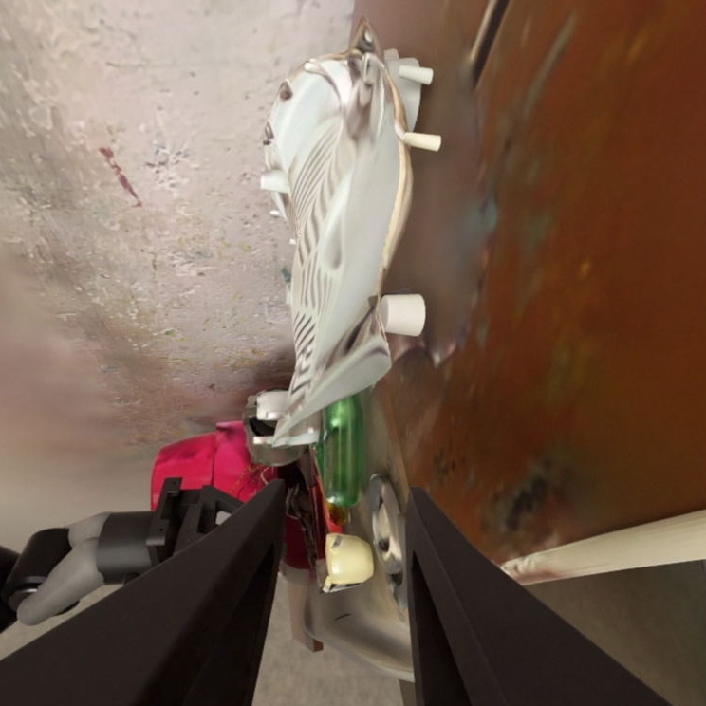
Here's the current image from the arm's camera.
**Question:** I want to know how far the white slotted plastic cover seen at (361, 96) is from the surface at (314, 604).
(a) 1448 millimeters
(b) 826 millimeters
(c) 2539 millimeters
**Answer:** b

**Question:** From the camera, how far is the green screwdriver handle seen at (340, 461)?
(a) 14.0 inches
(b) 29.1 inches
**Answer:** a

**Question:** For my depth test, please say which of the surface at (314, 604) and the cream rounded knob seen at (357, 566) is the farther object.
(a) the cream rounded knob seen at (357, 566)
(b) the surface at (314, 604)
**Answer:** b

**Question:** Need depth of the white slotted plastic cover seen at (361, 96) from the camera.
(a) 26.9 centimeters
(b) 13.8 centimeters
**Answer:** a

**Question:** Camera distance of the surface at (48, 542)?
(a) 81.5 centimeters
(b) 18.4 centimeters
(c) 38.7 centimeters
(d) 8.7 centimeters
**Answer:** c

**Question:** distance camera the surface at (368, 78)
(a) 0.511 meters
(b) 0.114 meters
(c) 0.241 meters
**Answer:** c

